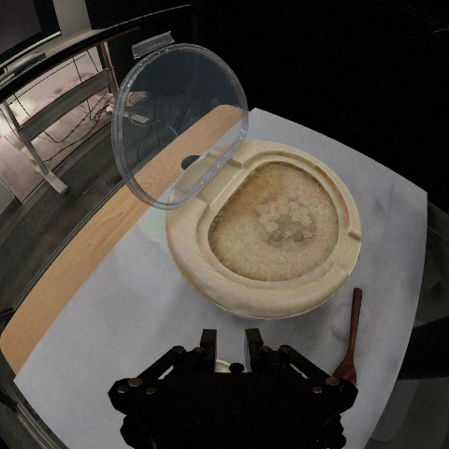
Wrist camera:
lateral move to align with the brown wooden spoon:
Right: 16 cm
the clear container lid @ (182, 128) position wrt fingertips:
Left: 4 cm, up: 15 cm, forward: 6 cm
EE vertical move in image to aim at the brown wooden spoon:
Down
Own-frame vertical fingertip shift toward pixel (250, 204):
Up
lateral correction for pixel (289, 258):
Right
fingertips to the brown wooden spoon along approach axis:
12 cm
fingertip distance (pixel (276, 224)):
12 cm
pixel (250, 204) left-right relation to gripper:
Right
